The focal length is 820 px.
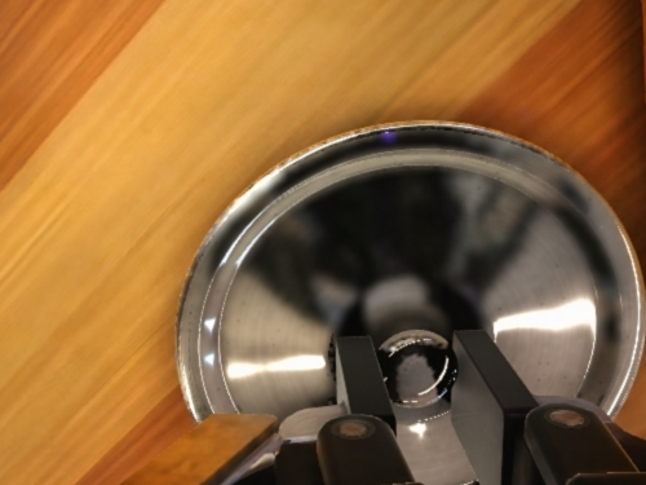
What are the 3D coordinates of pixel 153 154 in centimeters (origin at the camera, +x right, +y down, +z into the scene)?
(-3.6, -1.9, 17.2)

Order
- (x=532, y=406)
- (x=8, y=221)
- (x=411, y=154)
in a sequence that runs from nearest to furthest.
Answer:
(x=532, y=406), (x=411, y=154), (x=8, y=221)

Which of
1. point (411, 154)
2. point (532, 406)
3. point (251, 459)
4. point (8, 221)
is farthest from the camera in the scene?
point (8, 221)

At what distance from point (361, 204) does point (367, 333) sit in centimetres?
2.8

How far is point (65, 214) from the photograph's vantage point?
177 millimetres

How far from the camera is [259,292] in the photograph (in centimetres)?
16.8

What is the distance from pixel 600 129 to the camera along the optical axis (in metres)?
0.174

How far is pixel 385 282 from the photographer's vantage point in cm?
16.5

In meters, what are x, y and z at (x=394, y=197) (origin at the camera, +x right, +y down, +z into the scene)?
(0.014, -0.009, 0.161)

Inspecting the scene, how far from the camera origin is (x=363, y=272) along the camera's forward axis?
0.165 m

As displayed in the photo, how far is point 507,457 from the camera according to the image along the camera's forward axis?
13.6 cm

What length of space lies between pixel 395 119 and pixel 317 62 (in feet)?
0.067

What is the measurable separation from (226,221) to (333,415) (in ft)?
0.143

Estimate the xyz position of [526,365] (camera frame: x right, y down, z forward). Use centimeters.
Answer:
(4.4, 2.6, 17.7)

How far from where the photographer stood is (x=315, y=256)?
0.165m

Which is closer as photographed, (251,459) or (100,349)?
(251,459)

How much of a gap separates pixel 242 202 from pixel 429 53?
0.160 feet

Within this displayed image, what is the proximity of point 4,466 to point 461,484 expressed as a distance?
113 mm

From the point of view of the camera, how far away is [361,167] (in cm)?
15.8

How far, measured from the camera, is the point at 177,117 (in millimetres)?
169

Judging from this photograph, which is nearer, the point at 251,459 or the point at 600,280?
the point at 251,459

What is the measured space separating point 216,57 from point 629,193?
0.305ft

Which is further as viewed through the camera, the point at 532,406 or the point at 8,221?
the point at 8,221
